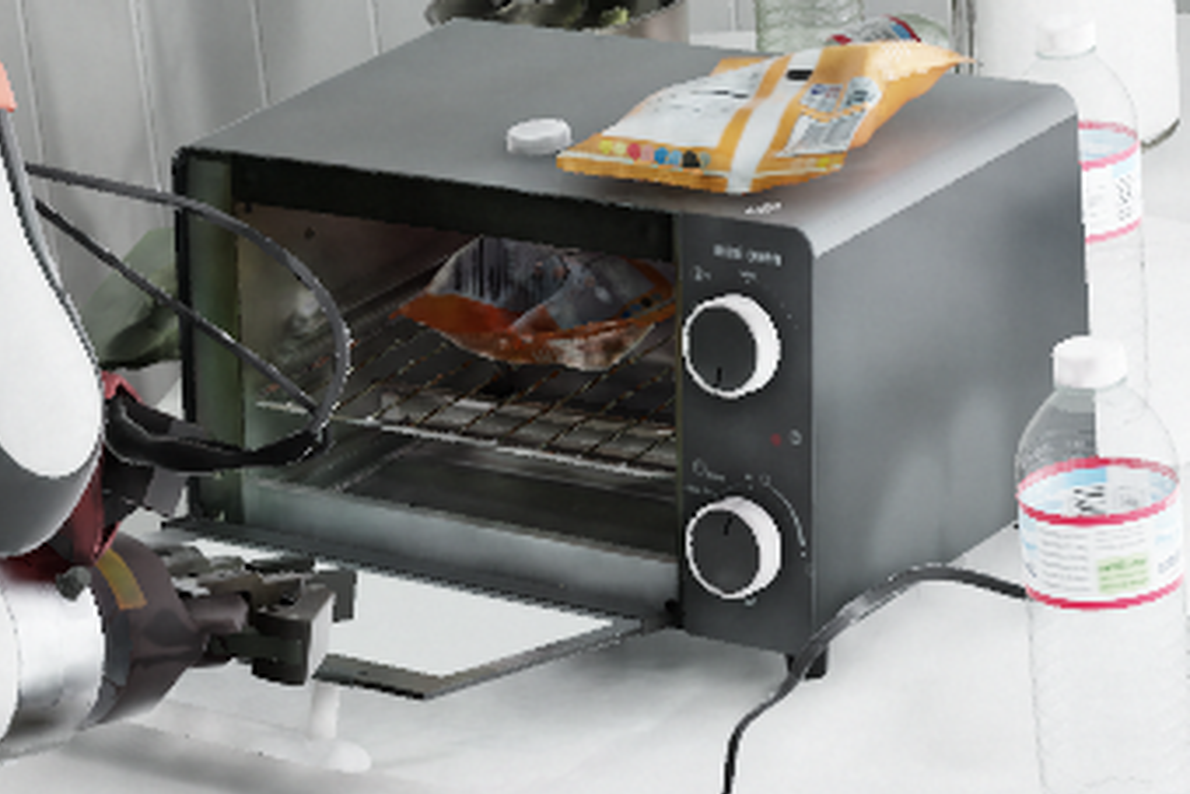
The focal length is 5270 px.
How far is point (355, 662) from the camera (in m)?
2.215
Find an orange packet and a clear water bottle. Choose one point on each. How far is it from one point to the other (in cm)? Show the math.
Orange packet: at (796, 96), depth ≈ 224.6 cm
Clear water bottle: at (1125, 711), depth ≈ 207.0 cm
Gap across the image ≈ 28.7 cm
Depth gap = 224.6 - 207.0 = 17.6 cm
Distance = sqrt(gap across the image^2 + depth gap^2) = sqrt(28.7^2 + 17.6^2) = 33.7 cm
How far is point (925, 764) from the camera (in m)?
2.180
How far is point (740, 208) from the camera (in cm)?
222.0
